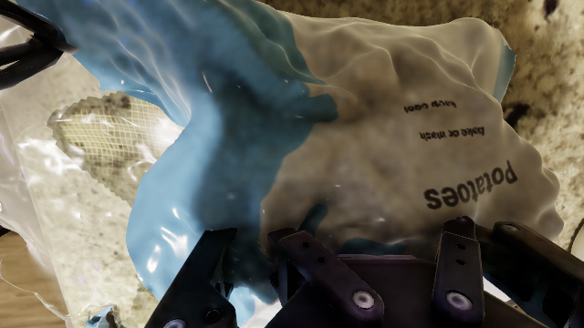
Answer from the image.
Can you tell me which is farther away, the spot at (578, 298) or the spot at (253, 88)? The spot at (253, 88).
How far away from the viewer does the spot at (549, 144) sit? Roughly 249 mm.
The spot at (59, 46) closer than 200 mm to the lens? Yes.
